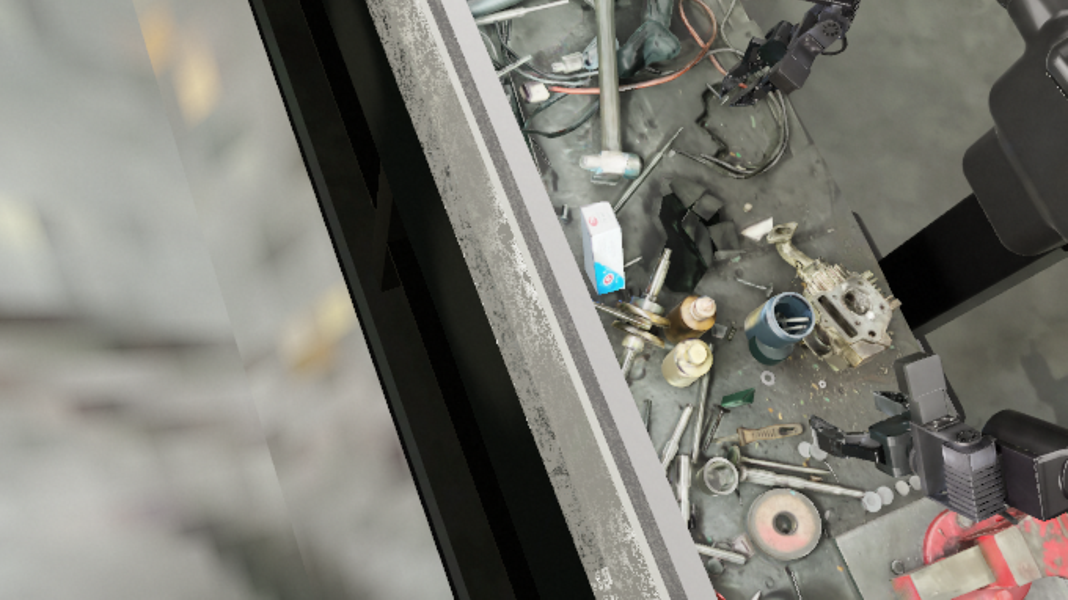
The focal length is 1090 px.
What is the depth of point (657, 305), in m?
1.619
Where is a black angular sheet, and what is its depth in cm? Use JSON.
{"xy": [690, 225], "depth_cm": 169.7}
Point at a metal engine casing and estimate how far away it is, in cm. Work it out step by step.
Pixel: (861, 314)
Edge pixels: (766, 236), (881, 351)
Apparent span = √((881 - 766)² + (351 - 236)²) = 163 px
True span ≈ 24.1 cm
Distance from the camera = focal length · true span / apparent span = 1090 · 24.1 / 163 = 161.2 cm
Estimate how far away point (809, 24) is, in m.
1.693
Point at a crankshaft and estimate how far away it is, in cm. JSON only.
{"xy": [640, 321], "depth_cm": 160.9}
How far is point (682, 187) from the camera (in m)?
1.743
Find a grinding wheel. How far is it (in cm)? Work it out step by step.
Pixel: (775, 506)
Edge pixels: (747, 524), (821, 524)
Apparent span = 821 - 747 = 74 px
True span ≈ 10.2 cm
Distance from the camera = focal length · true span / apparent span = 1090 · 10.2 / 74 = 150.2 cm
